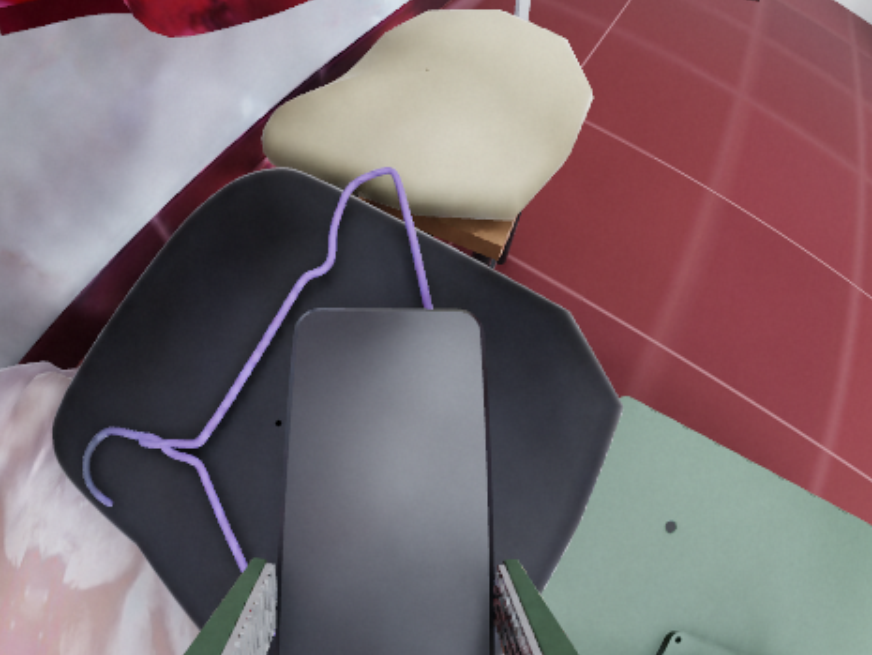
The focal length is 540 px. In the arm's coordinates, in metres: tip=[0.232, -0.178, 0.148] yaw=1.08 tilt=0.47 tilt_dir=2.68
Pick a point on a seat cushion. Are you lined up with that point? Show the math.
Seat cushion: pixel (481, 111)
Where the gripper would land: (392, 570)
Offset right in the picture ~ 0.080 m
Offset up in the picture ~ 0.367 m
Picture right, in the arm's axes = (cos(yaw), sin(yaw)) = (cos(1.08), sin(1.08)) = (0.471, 0.882)
Picture up, in the arm's axes = (-sin(yaw), cos(yaw)) = (-0.882, 0.471)
Move = offset right * picture right + offset up * picture up = 0.080 * (0.471, 0.882) + 0.367 * (-0.882, 0.471) = (-0.286, 0.243) m
Target = tip + move = (0.232, -0.178) + (-0.286, 0.243) = (-0.054, 0.065) m
Distance to move = sqrt((-0.286)**2 + 0.243**2) = 0.375 m
Lined up (within 0.02 m)? 0.375 >= 0.02, so no
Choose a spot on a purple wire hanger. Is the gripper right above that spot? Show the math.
Purple wire hanger: pixel (105, 432)
Where the gripper would land: (392, 570)
Offset right in the picture ~ -0.192 m
Offset up in the picture ~ 0.075 m
Picture right, in the arm's axes = (cos(yaw), sin(yaw)) = (cos(1.08), sin(1.08)) = (0.471, 0.882)
Picture up, in the arm's axes = (-sin(yaw), cos(yaw)) = (-0.882, 0.471)
Move = offset right * picture right + offset up * picture up = -0.192 * (0.471, 0.882) + 0.075 * (-0.882, 0.471) = (-0.157, -0.134) m
Target = tip + move = (0.232, -0.178) + (-0.157, -0.134) = (0.075, -0.312) m
Distance to move = sqrt((-0.157)**2 + (-0.134)**2) = 0.206 m
Lined up (within 0.02 m)? 0.206 >= 0.02, so no
